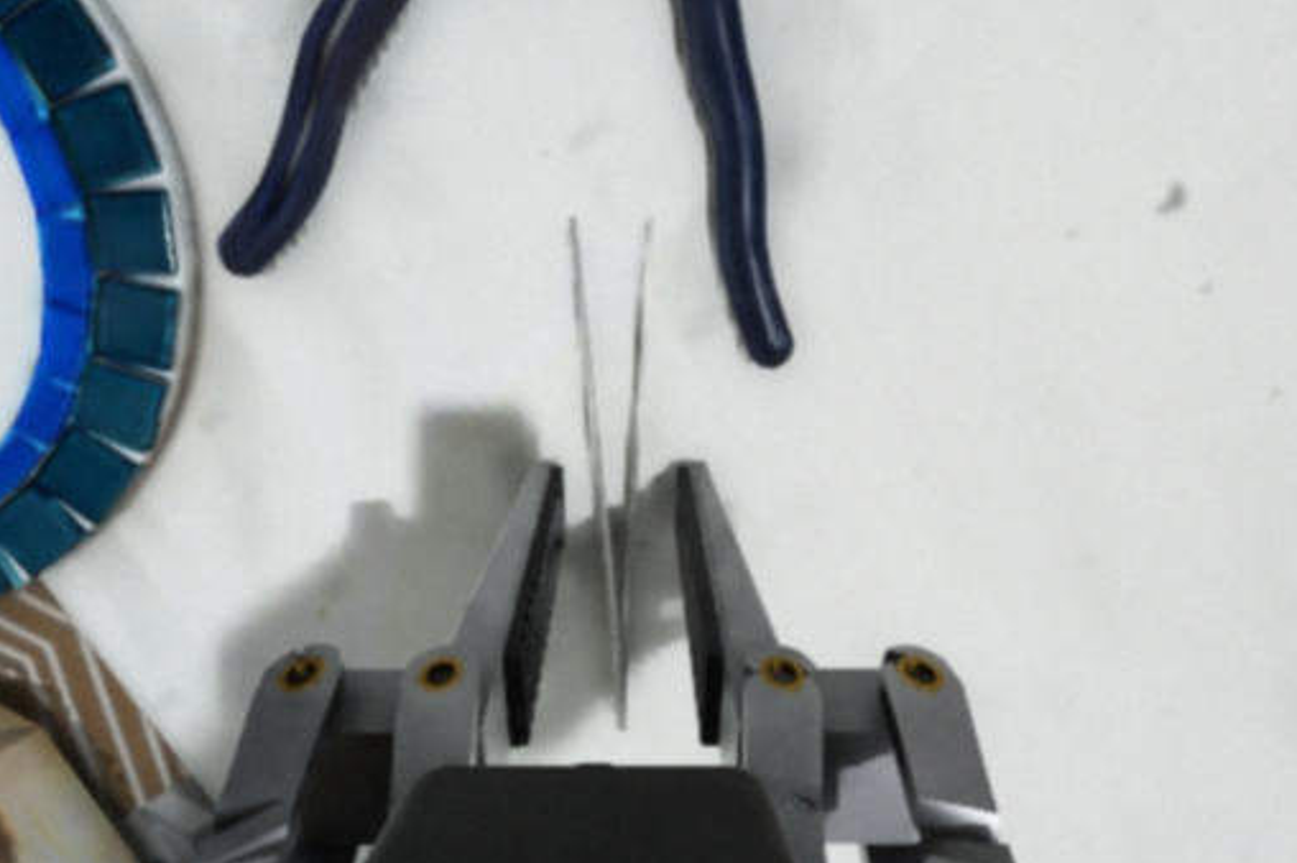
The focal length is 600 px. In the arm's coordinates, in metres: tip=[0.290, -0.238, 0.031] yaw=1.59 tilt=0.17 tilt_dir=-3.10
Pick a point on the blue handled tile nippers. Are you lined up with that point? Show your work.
Blue handled tile nippers: at (734, 80)
Going straight down, the gripper lands at: (620, 495)
Gap right in the picture: about 0.027 m
Gap up in the picture: about 0.101 m
Picture right, in the arm's axes = (cos(yaw), sin(yaw)) = (cos(1.59), sin(1.59)) = (-0.019, 1.000)
Picture up, in the arm's axes = (-sin(yaw), cos(yaw)) = (-1.000, -0.019)
Move = gap right * picture right + gap up * picture up = 0.027 * (-0.019, 1.000) + 0.101 * (-1.000, -0.019) = (-0.102, 0.025) m
Target = tip + move = (0.290, -0.238) + (-0.102, 0.025) = (0.188, -0.213) m
Length of the move = sqrt((-0.102)^2 + 0.025^2) = 0.105 m
Lined up (within 0.02 m)? 0.105 >= 0.02, so no
